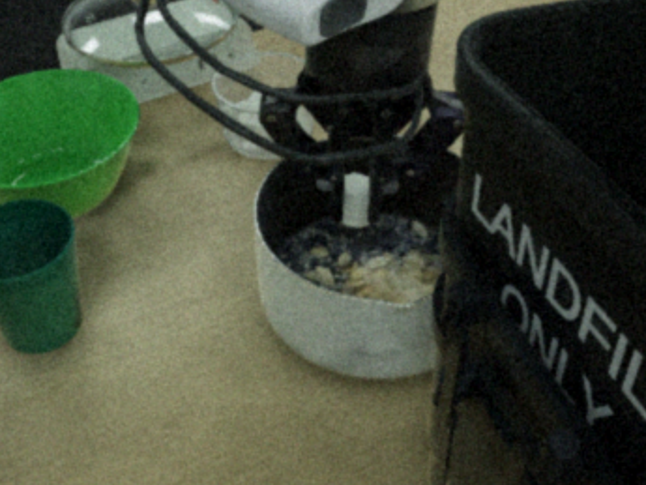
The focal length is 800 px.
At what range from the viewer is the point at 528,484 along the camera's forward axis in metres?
0.298

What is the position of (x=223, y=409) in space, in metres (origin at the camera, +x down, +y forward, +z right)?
(0.104, 0.512, -0.063)

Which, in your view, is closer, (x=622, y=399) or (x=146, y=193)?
(x=622, y=399)

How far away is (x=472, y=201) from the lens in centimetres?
29.9

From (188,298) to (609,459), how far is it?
14.79 inches

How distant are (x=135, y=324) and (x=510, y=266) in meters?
0.340

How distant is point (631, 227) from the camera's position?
0.681 ft

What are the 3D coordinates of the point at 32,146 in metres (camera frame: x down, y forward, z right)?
(-0.083, 0.682, -0.253)

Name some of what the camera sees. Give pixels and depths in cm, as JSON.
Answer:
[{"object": "dark green cup", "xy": [44, 309], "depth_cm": 50.5}, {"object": "green bowl", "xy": [68, 146], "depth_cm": 69.0}]

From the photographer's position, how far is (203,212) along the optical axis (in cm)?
64.2

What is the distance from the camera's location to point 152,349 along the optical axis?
545 mm

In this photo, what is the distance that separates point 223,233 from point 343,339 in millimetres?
169

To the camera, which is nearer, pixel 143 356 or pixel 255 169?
pixel 143 356

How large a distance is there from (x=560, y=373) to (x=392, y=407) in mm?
253

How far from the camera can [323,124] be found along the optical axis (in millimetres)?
506

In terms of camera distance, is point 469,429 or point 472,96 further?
point 469,429

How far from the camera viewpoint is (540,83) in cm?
31.8

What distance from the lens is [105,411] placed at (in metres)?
0.510
